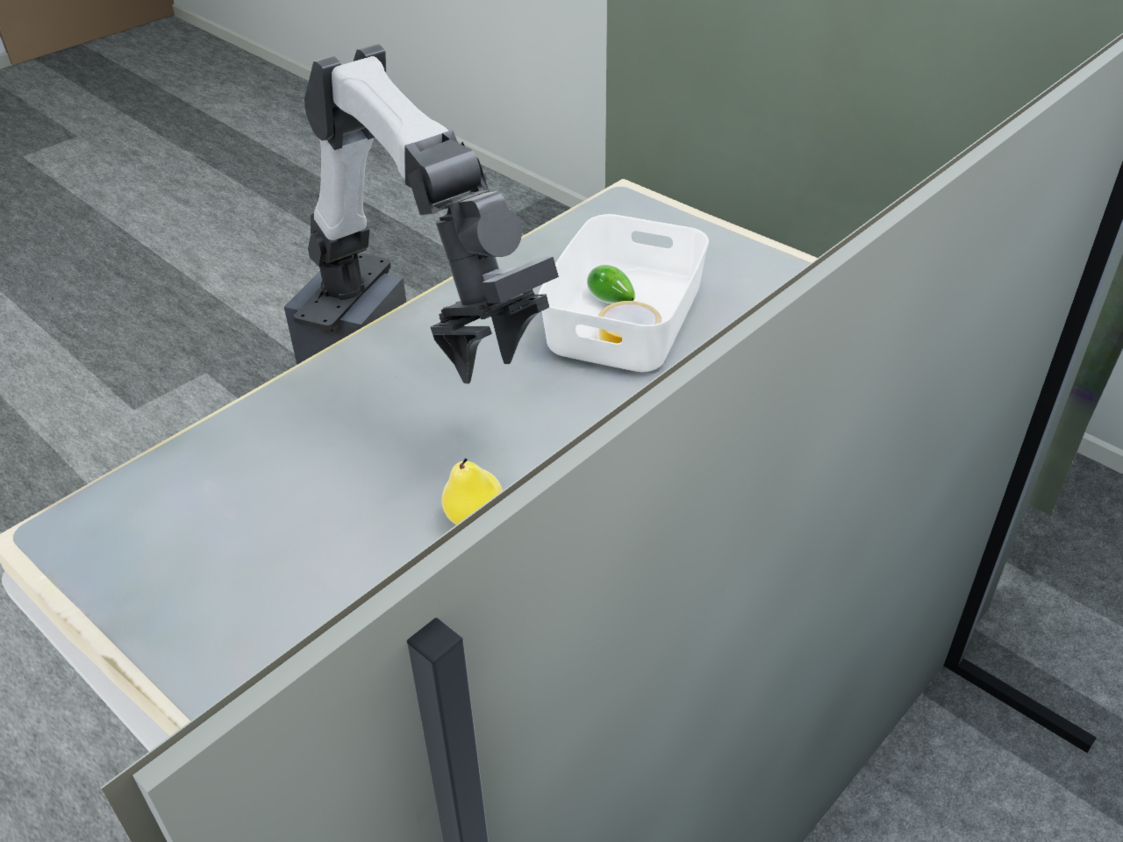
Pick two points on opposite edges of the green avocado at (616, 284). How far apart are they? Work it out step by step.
Real size ≈ 7.3 cm
Edges: (587, 284), (632, 284)
Size in pixels = 632 - 587 = 45 px
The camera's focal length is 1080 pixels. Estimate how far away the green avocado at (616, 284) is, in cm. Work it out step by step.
Distance = focal length * real size / size in pixels = 1080 * 7.3 / 45 = 175.2 cm
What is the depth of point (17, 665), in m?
2.156
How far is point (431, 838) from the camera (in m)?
0.788
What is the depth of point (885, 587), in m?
1.477
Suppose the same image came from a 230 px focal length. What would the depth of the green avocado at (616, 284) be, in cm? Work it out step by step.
Distance = focal length * real size / size in pixels = 230 * 7.3 / 45 = 37.3 cm
